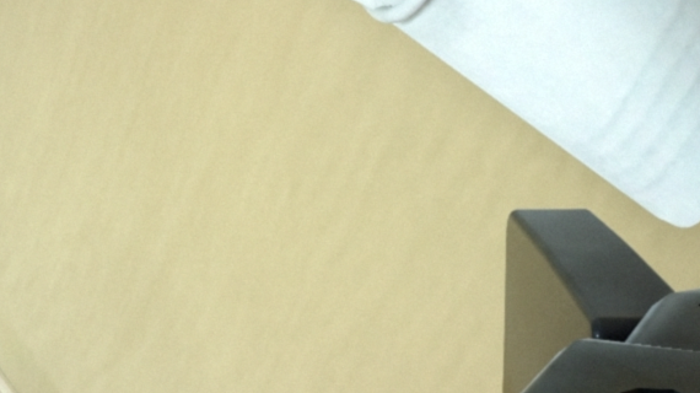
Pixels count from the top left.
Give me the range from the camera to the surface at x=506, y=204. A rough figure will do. Its depth is about 38 centimetres.
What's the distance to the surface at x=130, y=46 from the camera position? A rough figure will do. 47 centimetres or so.
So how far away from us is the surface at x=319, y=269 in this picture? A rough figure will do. 43 centimetres.
